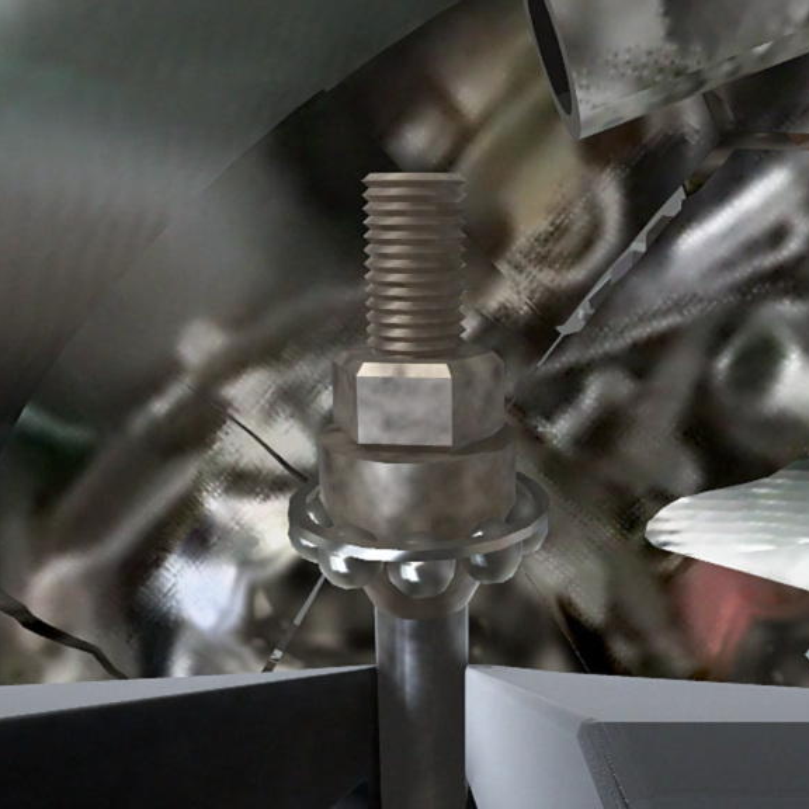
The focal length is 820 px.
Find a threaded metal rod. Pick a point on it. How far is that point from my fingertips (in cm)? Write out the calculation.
Where the fingertips would meet: pixel (425, 724), depth ~ 9.2 cm
Threaded metal rod: pixel (423, 549), depth ~ 6.8 cm
Ahead = object depth - fingertip depth = 6.8 - 9.2 = -2.4 cm
Right of the fingertips ~ 0.1 cm
Down from the fingertips ~ -2.4 cm
Straight-line distance = sqrt(ahead**2 + right**2 + down**2) = sqrt((-2.4)**2 + 0.1**2 + (-2.4)**2) = 3.4 cm
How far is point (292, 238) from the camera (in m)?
0.108
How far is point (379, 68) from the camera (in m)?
0.109
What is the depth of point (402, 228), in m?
0.070
